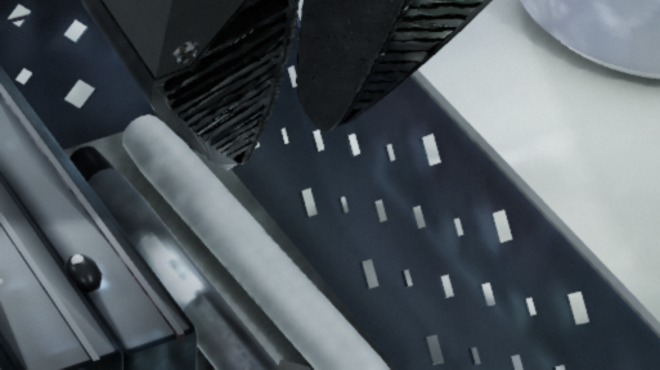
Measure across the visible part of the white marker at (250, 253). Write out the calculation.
Real size ≈ 1.1 cm
Edge pixels: (230, 273), (270, 236)
Apparent size = sqrt((270 - 230)^2 + (273 - 236)^2) = 54 px
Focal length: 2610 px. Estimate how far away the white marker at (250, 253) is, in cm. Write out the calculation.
Distance from the camera = focal length * real size / apparent size = 2610 * 1.1 / 54 = 53.2 cm
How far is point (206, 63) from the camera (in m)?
0.422
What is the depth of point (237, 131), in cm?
44.9
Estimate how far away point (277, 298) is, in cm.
53.1
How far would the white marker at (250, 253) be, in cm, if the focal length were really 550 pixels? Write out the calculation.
Distance from the camera = focal length * real size / apparent size = 550 * 1.1 / 54 = 11.2 cm
